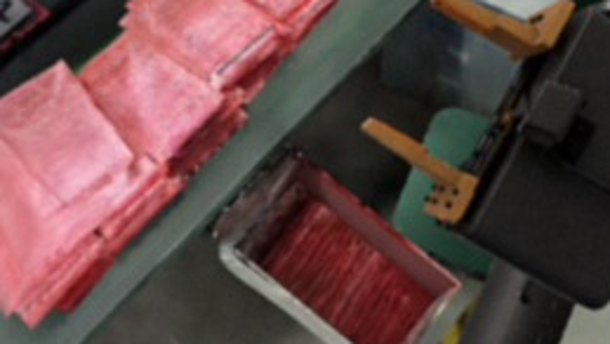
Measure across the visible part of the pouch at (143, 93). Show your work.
Actual size ≈ 17.6 cm
Opposite edges: (116, 124), (174, 61)
Apparent size = √((174 - 116)² + (124 - 61)²) = 86 px
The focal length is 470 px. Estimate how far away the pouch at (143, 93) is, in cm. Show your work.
Depth = focal length · actual size / apparent size = 470 · 17.6 / 86 = 96.2 cm
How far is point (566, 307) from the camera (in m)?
0.390
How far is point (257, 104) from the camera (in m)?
1.053
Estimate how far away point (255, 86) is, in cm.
105.8
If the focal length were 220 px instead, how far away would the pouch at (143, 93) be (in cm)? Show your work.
Depth = focal length · actual size / apparent size = 220 · 17.6 / 86 = 45.0 cm
